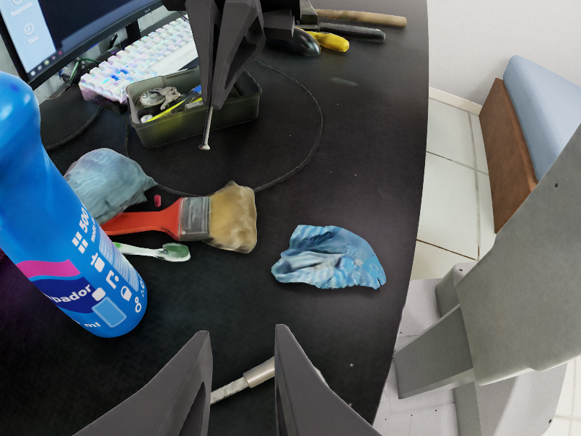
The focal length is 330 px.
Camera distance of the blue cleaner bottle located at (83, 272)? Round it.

7in

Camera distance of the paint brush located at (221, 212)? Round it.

12in

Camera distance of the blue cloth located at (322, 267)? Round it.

11in

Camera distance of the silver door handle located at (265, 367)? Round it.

9in

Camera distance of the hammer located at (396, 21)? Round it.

25in

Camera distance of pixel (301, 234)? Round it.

12in

